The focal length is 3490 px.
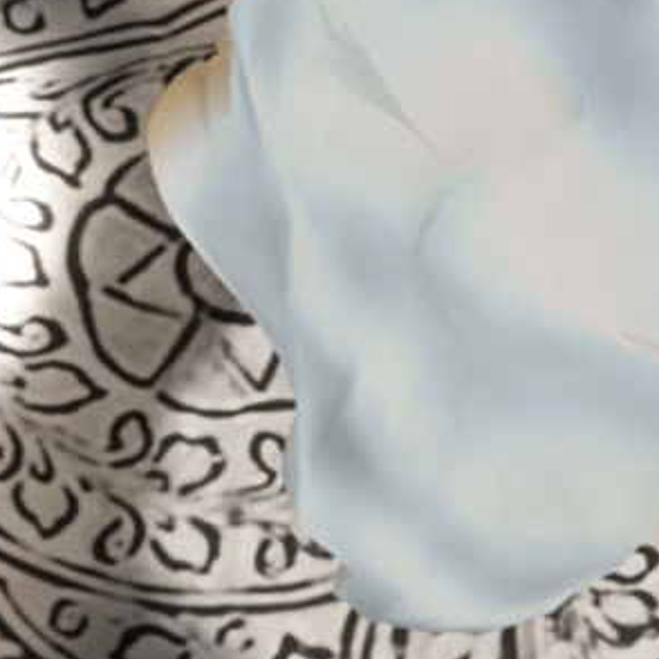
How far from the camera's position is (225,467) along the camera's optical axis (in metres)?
0.563

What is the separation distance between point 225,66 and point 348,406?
0.243 feet

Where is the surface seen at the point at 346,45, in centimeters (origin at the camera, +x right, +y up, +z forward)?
(0.2, 3.8, 47.3)

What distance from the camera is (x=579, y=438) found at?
0.455m

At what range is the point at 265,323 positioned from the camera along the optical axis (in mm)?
508

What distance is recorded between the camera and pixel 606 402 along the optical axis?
0.451 m

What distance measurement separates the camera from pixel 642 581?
552mm

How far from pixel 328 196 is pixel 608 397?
0.048m

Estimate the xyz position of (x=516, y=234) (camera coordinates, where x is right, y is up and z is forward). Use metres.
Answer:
(0.024, 0.012, 0.444)

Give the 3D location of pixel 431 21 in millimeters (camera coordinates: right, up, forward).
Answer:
(13, 40, 459)

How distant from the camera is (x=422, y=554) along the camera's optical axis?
1.563 feet

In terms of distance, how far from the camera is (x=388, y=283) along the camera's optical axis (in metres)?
0.466

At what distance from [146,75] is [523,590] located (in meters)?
0.165

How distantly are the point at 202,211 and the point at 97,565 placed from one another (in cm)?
7.2

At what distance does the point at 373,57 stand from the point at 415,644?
120 mm

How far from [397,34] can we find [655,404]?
60 millimetres

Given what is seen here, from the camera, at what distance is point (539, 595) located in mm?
475

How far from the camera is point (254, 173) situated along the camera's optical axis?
0.506 meters
